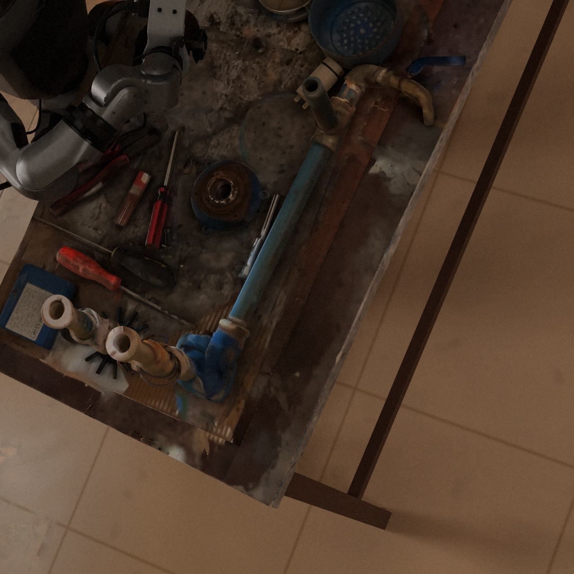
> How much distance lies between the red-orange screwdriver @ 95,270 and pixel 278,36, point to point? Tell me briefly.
Approximately 0.42 m.
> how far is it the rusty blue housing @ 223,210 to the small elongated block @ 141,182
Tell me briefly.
Roughly 0.14 m.
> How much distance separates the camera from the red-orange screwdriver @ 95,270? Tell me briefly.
About 1.92 m from the camera.
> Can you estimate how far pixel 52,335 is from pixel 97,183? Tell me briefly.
It's about 0.23 m.
